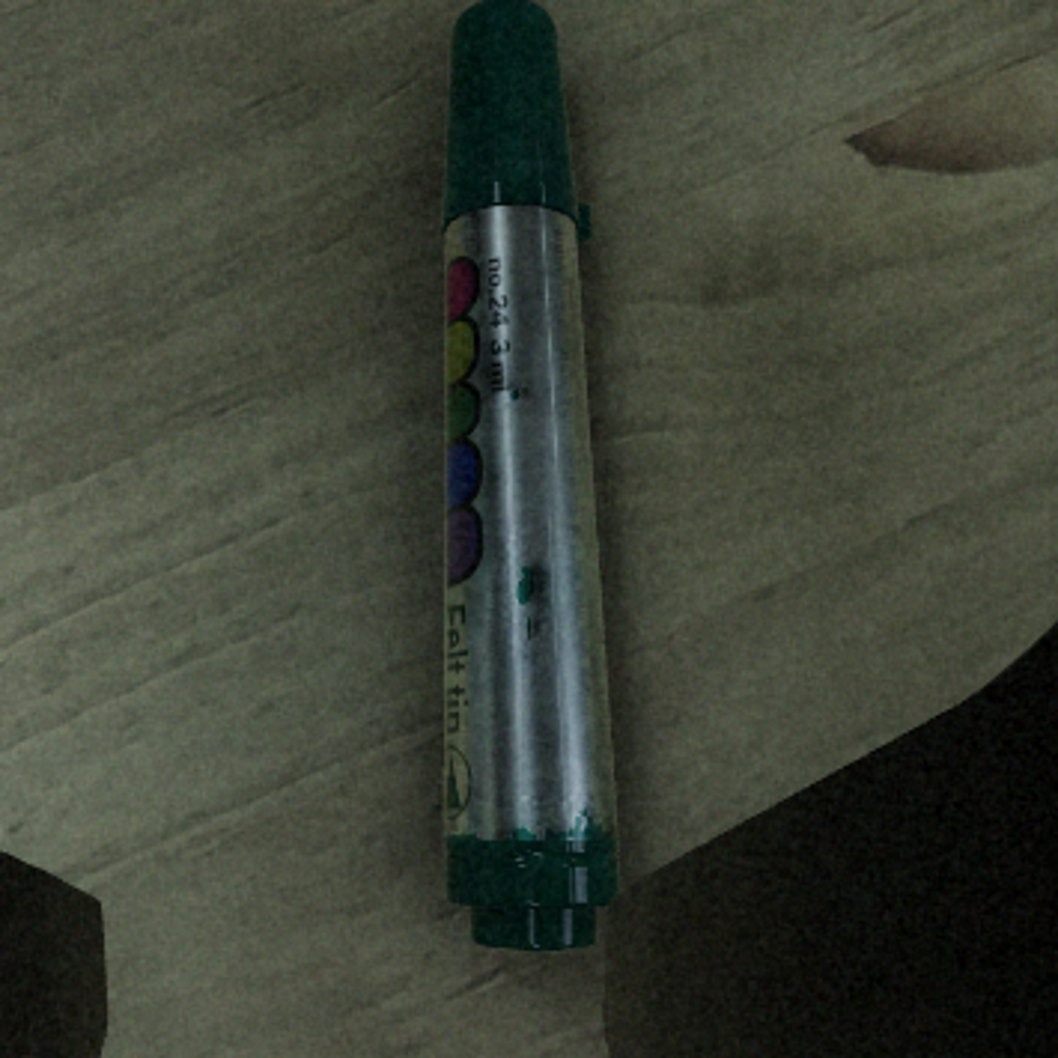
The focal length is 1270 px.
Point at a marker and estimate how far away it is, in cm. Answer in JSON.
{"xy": [543, 692], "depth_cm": 13.9}
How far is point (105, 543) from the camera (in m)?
0.168
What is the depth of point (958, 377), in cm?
16.7
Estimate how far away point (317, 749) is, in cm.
15.8
